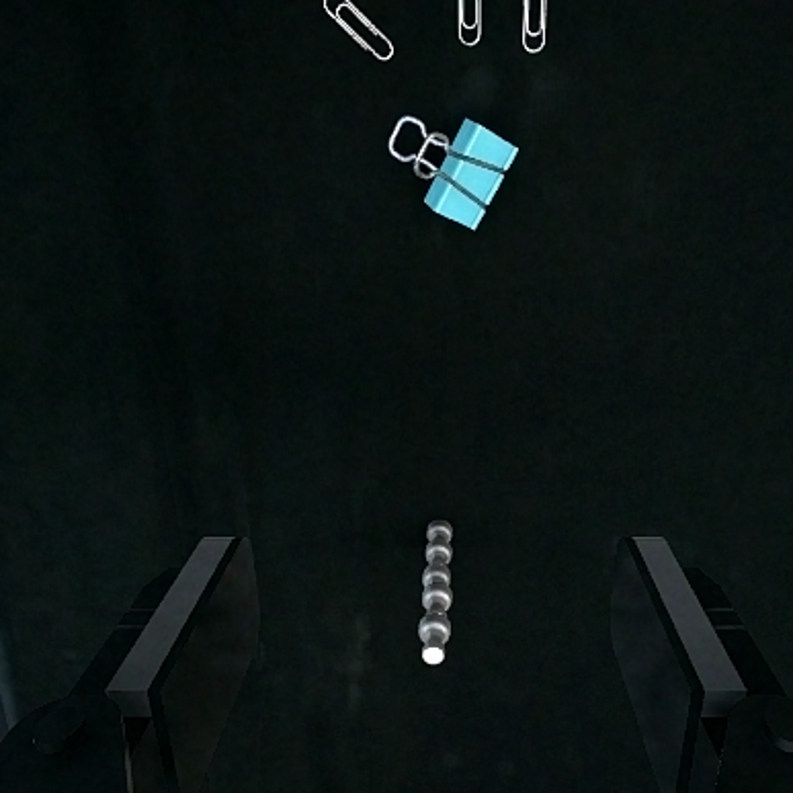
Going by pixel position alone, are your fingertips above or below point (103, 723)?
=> In the picture, the fingertips are above point (103, 723).
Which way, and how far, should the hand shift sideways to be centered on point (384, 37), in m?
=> The lateral move that lines the hand up with point (384, 37) is 0.020 m to the left.
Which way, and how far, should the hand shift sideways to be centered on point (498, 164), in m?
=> The lateral move that lines the hand up with point (498, 164) is 0.019 m to the right.
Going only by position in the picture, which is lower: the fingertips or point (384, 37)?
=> In the picture, the fingertips appear lower than point (384, 37).
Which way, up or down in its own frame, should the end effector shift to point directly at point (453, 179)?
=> For pointing at point (453, 179), the required vertical shift in the gripper's frame is up.
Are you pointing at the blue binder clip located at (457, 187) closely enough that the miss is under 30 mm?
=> No
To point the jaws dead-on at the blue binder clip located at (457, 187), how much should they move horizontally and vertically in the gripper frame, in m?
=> The alignment correction needed for the blue binder clip located at (457, 187) in the end effector's frame is 0.005 m to the right and 0.056 m up.
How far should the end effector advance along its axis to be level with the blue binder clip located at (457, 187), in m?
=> Along the tool axis, the blue binder clip located at (457, 187) sits beyond the tool tip by 0.146 m.
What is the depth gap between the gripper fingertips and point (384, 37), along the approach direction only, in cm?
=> The approach depth from the fingertips to point (384, 37) is about 16.2 cm.
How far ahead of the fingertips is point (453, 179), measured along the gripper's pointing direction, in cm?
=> The gripper's remaining advance to be level with point (453, 179) is 14.7 cm.
